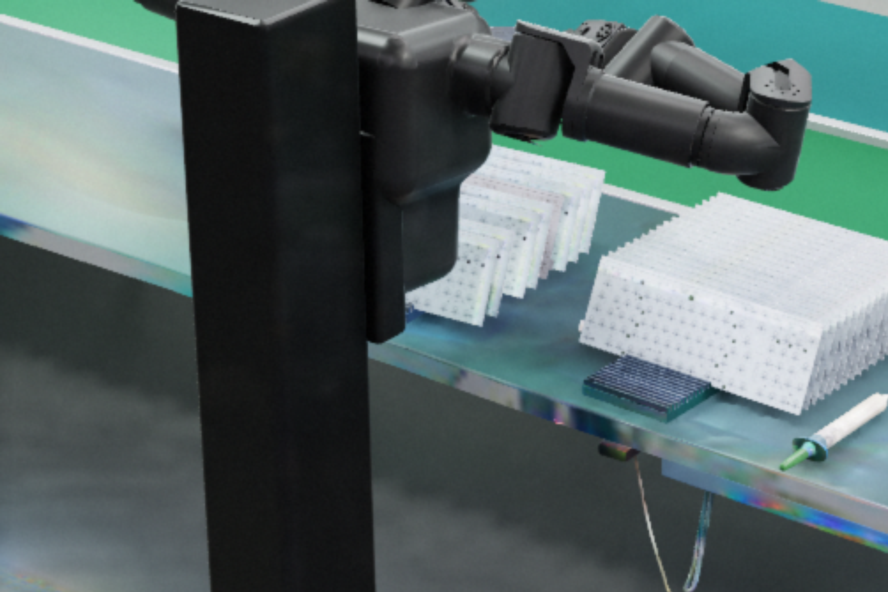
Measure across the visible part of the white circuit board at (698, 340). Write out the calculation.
True span ≈ 12.0 cm
Opposite edges: (688, 374), (715, 291)
Span in pixels = √((715 − 688)² + (374 − 291)²) = 87 px
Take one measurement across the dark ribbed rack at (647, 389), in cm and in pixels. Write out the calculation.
True span ≈ 15.2 cm
Opposite edges: (596, 372), (696, 405)
Span in pixels = √((696 − 596)² + (405 − 372)²) = 105 px
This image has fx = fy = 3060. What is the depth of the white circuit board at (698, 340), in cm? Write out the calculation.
Distance from the camera = focal length × true span ÷ span in pixels = 3060 × 12.0 ÷ 87 = 422.1 cm
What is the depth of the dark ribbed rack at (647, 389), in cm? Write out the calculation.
Distance from the camera = focal length × true span ÷ span in pixels = 3060 × 15.2 ÷ 105 = 443.0 cm
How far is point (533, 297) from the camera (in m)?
4.485
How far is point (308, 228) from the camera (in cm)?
376.5
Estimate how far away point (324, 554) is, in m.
3.968
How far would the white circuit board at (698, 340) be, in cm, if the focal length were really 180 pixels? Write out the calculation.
Distance from the camera = focal length × true span ÷ span in pixels = 180 × 12.0 ÷ 87 = 24.8 cm
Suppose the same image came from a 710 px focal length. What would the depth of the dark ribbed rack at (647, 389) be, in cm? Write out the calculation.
Distance from the camera = focal length × true span ÷ span in pixels = 710 × 15.2 ÷ 105 = 102.8 cm
